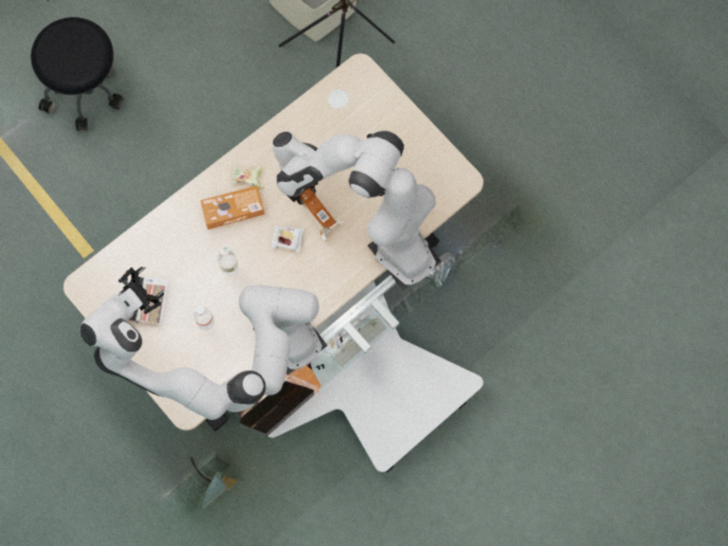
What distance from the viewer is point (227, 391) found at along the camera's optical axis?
3.884 m

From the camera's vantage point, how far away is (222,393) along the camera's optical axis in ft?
12.779

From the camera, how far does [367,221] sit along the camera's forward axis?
15.012 feet

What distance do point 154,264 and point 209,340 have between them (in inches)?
13.24

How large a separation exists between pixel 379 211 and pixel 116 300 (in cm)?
88.5

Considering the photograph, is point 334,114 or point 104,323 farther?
point 334,114

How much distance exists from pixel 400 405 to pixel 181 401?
1267 millimetres

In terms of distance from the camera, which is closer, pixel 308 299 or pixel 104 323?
pixel 104 323

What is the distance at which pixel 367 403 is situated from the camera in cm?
492.9

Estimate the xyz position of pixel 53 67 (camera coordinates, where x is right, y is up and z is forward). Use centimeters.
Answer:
(-119.8, 79.2, 496.3)

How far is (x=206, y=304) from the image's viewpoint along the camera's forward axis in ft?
14.714

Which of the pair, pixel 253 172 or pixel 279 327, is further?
pixel 253 172

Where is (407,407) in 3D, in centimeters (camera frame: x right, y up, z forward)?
(16.5, -51.4, 492.8)

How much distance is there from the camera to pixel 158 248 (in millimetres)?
4536

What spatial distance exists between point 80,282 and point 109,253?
14.2cm

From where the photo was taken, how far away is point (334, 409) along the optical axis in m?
4.921

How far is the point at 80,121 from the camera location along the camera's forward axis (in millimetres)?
5355

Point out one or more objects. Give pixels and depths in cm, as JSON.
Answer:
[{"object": "closed orange box", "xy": [229, 210], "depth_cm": 452.4}, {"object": "opened box", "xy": [307, 200], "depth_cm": 449.0}, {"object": "clear water bottle", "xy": [230, 269], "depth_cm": 442.1}, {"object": "white packaged snack cake", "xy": [284, 237], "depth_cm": 452.2}, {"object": "small green snack bag", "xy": [245, 175], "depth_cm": 458.4}]
